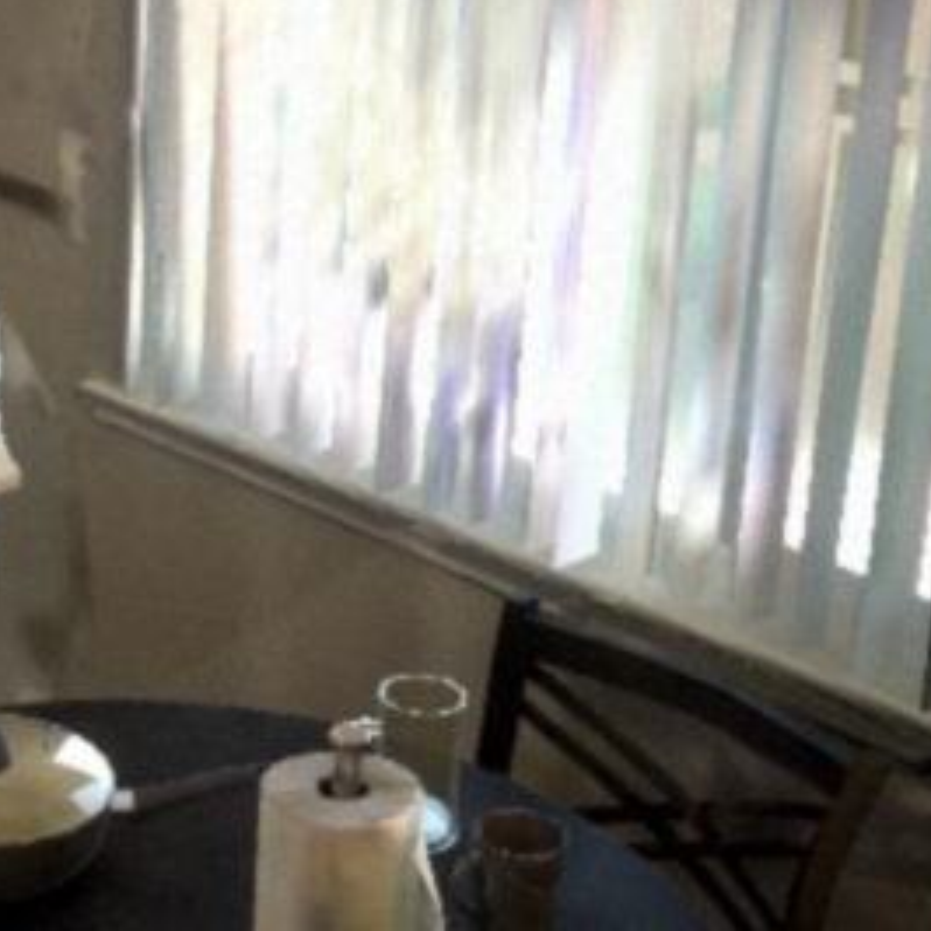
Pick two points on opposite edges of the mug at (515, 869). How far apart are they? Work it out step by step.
Actual size ≈ 10.6 cm
Edges: (448, 869), (563, 869)
Apparent size = 563 − 448 = 115 px
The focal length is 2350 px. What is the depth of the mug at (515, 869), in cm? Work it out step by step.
Distance = focal length × actual size / apparent size = 2350 × 10.6 / 115 = 216.6 cm
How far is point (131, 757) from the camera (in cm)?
251.5
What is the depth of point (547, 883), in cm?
216.2
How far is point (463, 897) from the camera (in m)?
2.278
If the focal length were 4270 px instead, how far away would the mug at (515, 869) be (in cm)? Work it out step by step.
Distance = focal length × actual size / apparent size = 4270 × 10.6 / 115 = 393.6 cm
